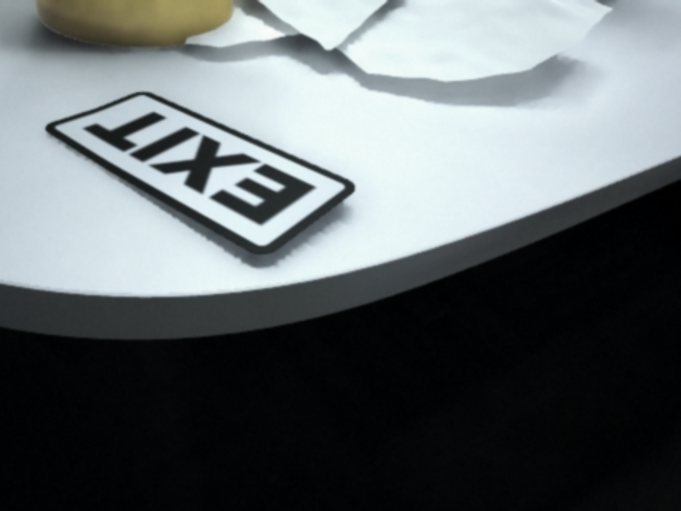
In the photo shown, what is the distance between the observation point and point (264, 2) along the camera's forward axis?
0.271 meters

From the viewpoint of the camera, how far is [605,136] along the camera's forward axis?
0.765 feet

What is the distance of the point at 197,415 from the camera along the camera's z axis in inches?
35.35

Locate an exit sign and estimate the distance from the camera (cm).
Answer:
(132, 138), 18.0 cm

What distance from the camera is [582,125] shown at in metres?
0.239

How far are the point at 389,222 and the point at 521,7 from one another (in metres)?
0.164

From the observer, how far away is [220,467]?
32.86 inches

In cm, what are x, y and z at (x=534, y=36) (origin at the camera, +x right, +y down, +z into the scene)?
(8.5, -9.7, 25.6)

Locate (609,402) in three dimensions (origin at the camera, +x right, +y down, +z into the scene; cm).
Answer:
(48.1, 26.4, 105.0)

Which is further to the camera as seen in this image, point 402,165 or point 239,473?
point 239,473

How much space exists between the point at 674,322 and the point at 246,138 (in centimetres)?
131.0

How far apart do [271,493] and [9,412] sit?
16.97 inches

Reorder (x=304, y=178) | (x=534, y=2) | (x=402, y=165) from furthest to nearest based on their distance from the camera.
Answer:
(x=534, y=2), (x=402, y=165), (x=304, y=178)

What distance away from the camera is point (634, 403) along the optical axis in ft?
3.467

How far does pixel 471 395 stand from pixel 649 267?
66.8 cm

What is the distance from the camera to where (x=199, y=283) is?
135 millimetres

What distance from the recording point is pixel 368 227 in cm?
16.2

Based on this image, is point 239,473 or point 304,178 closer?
point 304,178
